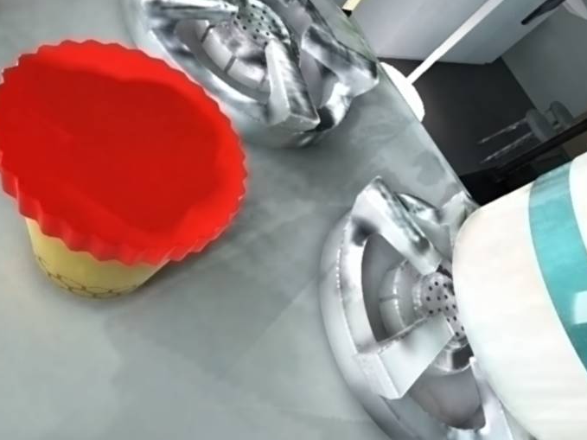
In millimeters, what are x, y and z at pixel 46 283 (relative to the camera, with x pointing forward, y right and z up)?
(98, -72, -18)

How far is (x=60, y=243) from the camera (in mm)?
69

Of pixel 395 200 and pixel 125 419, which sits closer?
pixel 125 419

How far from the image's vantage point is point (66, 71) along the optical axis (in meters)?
0.070

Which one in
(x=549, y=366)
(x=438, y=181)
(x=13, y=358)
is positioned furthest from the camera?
(x=438, y=181)

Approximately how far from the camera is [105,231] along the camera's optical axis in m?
0.060

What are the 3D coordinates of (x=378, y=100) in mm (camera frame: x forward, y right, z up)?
(266, 55, 78)

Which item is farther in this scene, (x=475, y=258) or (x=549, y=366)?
(x=475, y=258)

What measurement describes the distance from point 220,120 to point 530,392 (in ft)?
0.464

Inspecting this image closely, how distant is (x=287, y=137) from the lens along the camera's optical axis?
0.588 ft

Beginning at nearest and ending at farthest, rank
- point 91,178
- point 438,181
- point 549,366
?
point 91,178 → point 549,366 → point 438,181

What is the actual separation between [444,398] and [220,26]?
0.676ft

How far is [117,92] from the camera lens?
0.246 ft

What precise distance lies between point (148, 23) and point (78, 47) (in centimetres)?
8.9

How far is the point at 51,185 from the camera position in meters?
0.058

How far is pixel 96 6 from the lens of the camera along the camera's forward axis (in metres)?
0.158

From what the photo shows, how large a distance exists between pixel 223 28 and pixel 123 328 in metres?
0.149

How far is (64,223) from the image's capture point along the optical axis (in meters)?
0.057

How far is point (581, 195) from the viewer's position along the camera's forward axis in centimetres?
13.6

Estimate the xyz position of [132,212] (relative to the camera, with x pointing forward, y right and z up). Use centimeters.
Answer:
(6.5, -3.0, 0.1)

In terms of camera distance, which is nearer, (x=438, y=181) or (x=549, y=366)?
(x=549, y=366)

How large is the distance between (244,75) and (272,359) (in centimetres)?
13.6

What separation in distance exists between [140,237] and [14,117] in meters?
0.029
